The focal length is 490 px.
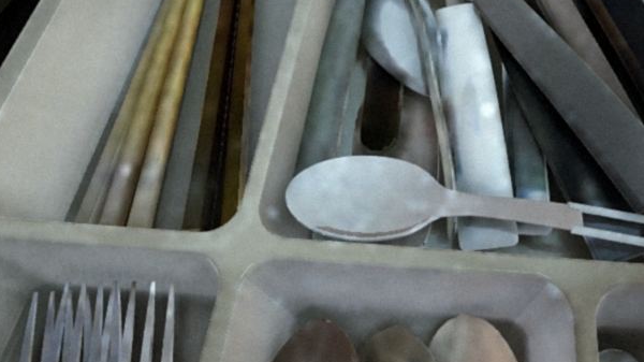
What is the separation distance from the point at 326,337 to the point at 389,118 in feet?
0.26

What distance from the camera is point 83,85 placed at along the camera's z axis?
0.21m

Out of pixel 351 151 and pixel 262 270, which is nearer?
pixel 262 270

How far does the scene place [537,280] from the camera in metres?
0.13

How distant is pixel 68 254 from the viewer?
0.546ft

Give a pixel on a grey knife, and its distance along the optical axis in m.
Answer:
(553, 57), 0.156 m

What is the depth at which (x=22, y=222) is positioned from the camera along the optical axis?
0.16 m

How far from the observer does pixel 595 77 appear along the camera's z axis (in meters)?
0.15

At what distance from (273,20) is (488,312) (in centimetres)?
15.9

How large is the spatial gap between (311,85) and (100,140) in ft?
0.31

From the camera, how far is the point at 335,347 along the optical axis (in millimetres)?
154

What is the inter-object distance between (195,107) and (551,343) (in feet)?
0.54

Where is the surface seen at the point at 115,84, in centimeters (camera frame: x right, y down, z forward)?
(-8.3, -4.3, 22.7)

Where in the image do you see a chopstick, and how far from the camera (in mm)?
(147, 188), 199 mm

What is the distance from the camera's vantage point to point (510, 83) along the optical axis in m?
0.18

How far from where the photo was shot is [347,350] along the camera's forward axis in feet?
0.49

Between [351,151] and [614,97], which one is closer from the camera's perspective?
[614,97]

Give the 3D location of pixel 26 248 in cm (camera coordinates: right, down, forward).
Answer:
(-8.2, 1.7, 16.8)

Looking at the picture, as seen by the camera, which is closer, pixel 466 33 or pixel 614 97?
pixel 614 97
